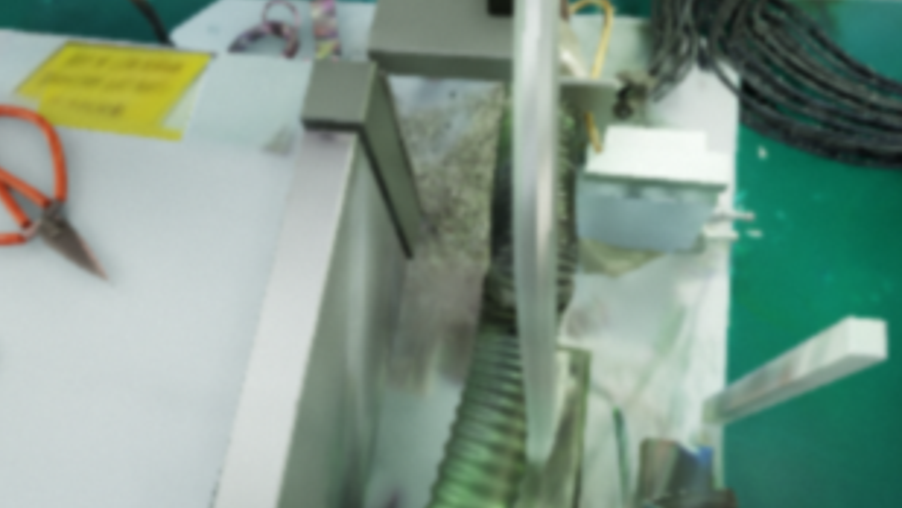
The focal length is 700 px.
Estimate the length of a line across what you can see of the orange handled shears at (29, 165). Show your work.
Actual size: about 6.2 cm
Edges: (8, 245), (42, 116)
Size in the image = sqrt((42 - 8)^2 + (245 - 116)^2) = 133 px
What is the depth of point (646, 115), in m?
0.448
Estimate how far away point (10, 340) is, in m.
0.290
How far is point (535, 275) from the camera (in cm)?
14.4
